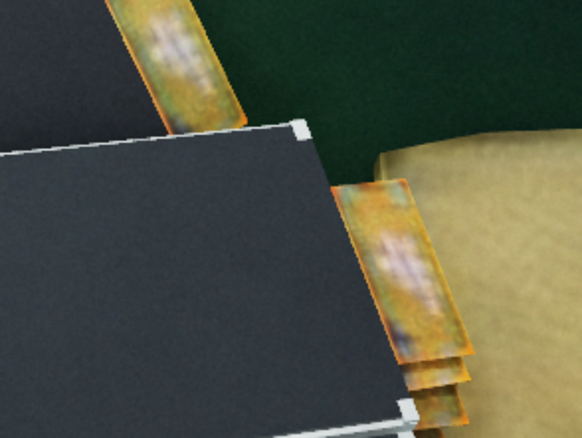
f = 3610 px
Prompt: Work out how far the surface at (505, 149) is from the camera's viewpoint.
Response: Roughly 485 mm.

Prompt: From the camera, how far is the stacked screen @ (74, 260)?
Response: Roughly 418 mm.

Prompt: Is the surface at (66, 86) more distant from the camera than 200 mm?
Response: Yes.

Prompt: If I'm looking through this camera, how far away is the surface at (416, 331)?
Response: Roughly 429 mm.

